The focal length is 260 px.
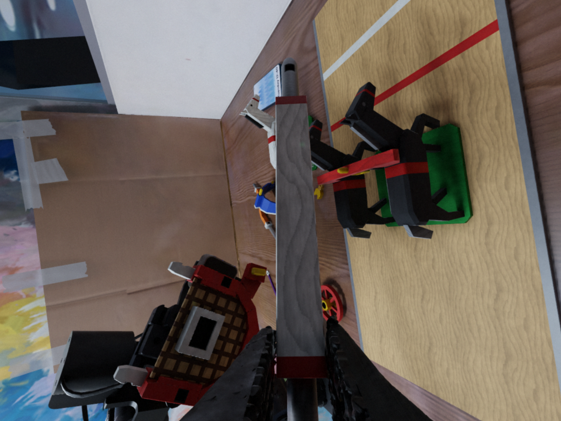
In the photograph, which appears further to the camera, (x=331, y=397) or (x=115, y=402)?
(x=115, y=402)

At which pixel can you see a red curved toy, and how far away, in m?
[248,279], 0.203 m

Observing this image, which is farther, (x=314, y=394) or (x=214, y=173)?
(x=214, y=173)

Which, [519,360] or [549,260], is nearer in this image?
[549,260]

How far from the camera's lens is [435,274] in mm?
301

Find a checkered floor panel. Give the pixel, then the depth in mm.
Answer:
(188, 347), 163 mm

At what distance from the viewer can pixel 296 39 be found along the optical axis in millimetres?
519

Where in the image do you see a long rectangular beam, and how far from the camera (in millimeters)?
[294, 264], 95 millimeters

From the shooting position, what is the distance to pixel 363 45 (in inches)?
14.25

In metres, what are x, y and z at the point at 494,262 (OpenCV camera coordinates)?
(0.207, 0.050, 0.247)

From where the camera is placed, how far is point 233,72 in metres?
0.738

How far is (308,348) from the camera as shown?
0.083 meters

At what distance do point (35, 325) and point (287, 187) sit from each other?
3.527 feet

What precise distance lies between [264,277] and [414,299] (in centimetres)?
23.0

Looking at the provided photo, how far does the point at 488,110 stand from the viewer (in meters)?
0.240

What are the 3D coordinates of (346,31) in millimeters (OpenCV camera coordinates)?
(99, -265, 388)

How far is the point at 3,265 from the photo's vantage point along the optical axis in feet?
2.528

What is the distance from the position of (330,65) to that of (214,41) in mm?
338

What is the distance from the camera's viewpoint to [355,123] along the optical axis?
0.719 feet

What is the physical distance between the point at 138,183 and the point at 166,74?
393 millimetres
